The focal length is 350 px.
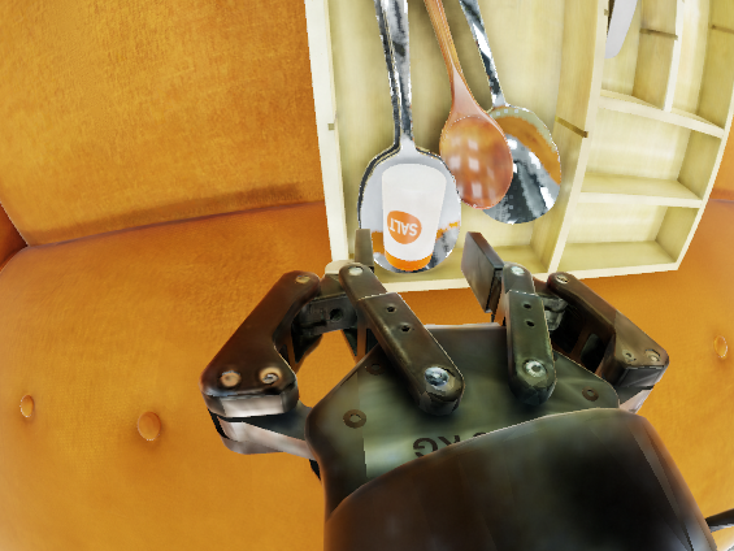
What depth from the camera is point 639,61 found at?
0.505 ft

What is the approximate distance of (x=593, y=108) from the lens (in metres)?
0.151

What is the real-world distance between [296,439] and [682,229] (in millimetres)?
328

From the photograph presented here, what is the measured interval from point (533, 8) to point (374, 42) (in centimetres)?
9.7

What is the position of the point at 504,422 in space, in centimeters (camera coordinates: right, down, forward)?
(3.1, 3.3, 7.1)

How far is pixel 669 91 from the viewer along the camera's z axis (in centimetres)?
13.8

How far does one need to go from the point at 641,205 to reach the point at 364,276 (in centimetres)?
26.3

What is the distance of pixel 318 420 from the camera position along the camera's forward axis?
0.072m

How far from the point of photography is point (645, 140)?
0.635 ft

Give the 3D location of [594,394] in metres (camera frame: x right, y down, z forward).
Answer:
(0.060, 0.031, 0.075)

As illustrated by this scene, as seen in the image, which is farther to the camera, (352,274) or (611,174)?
(611,174)

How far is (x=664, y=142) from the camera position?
0.631ft

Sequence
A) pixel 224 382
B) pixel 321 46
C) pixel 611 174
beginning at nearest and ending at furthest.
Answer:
1. pixel 224 382
2. pixel 321 46
3. pixel 611 174

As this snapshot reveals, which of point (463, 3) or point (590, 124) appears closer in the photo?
point (463, 3)

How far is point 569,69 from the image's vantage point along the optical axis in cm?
15.8

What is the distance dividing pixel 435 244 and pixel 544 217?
3.26 inches

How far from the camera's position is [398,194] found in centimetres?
16.8
